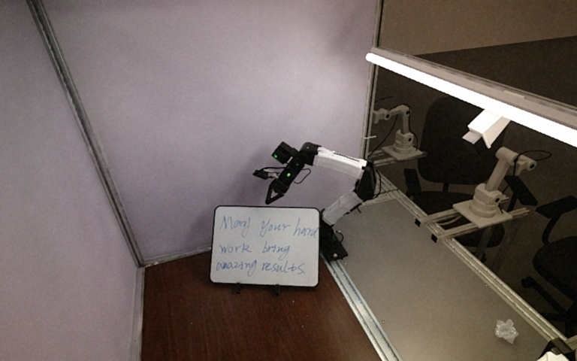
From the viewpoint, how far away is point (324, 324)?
3.555ft

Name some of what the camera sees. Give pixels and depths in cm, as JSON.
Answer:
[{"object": "crumpled plastic ball", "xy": [507, 329], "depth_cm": 99.4}, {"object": "whiteboard", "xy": [269, 247], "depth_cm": 122.6}]

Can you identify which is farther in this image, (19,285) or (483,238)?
(483,238)

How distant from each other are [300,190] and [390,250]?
1.521ft

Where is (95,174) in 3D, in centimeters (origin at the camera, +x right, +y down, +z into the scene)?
(-65.1, -2.2, 108.3)

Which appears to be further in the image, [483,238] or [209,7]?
[483,238]

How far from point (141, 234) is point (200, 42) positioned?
79.2cm

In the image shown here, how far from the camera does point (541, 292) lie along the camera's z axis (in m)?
1.922

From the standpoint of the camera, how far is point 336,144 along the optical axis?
1.407 m

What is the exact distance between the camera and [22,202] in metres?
0.615

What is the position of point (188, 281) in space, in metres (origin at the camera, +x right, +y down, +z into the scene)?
(-0.389, 0.394, 1.251)

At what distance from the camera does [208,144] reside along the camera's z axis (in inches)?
47.80

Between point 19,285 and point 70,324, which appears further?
point 70,324

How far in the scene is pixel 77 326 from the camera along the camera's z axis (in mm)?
734

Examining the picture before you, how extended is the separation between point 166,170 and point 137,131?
180 mm

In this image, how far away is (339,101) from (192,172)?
65.0 centimetres

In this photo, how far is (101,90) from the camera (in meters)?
1.008

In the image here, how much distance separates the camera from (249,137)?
1.253 m
